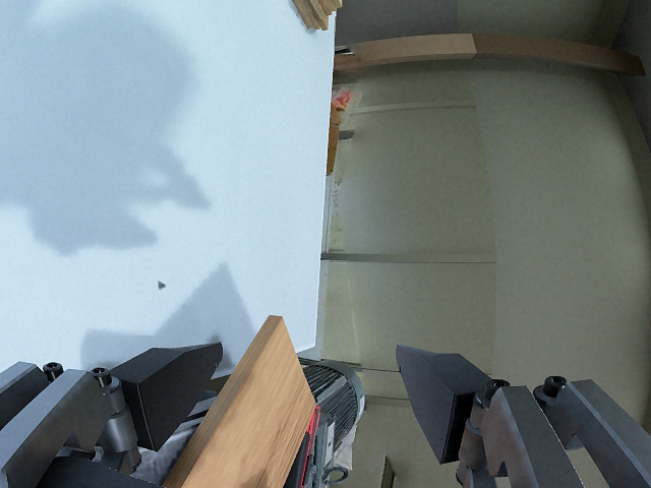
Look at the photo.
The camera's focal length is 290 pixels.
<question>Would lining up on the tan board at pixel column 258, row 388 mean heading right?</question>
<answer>Nope</answer>
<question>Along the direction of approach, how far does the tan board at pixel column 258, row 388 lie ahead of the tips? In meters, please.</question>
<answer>0.057 m</answer>
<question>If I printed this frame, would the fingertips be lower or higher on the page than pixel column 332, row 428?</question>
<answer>Higher</answer>
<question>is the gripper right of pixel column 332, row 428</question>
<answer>Nope</answer>
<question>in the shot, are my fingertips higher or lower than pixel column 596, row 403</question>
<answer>Higher</answer>
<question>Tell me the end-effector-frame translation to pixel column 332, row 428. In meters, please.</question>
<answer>Right 0.018 m, down 0.236 m and forward 0.278 m</answer>
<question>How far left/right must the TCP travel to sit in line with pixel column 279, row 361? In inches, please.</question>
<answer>Left 1.0 in</answer>
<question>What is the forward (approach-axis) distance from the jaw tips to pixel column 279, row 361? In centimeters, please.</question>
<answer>8.4 cm</answer>
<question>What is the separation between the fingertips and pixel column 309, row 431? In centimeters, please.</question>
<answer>22.8 cm</answer>
